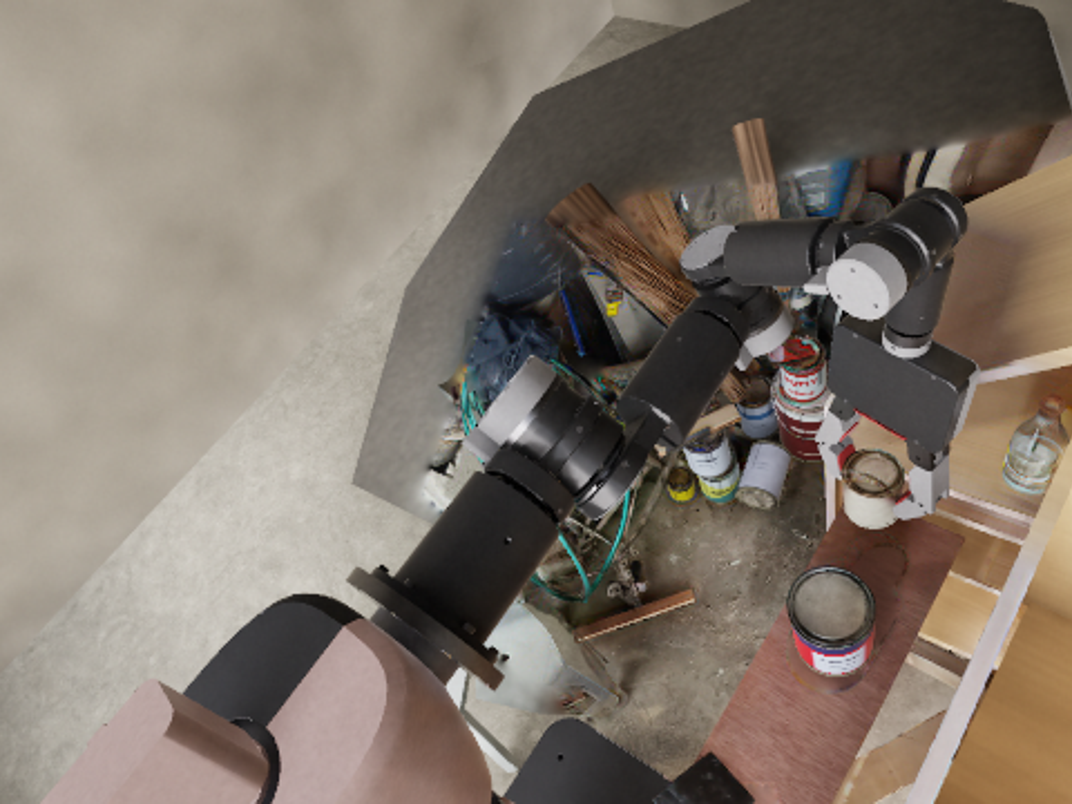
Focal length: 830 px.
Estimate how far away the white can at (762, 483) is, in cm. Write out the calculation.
Physical size ~ 17.1 cm
Edges: (754, 508), (775, 444)
Size in the image = sqrt((775 - 754)**2 + (508 - 444)**2) = 67 px
Depth = focal length * physical size / size in the image = 830 * 17.1 / 67 = 211.8 cm
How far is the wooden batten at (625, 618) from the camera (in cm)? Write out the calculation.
Physical size ~ 31.1 cm
Edges: (574, 637), (694, 595)
Size in the image = sqrt((694 - 574)**2 + (637 - 595)**2) = 127 px
Depth = focal length * physical size / size in the image = 830 * 31.1 / 127 = 203.3 cm
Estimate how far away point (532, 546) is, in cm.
74.6
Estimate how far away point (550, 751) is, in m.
1.670
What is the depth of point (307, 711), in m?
0.621
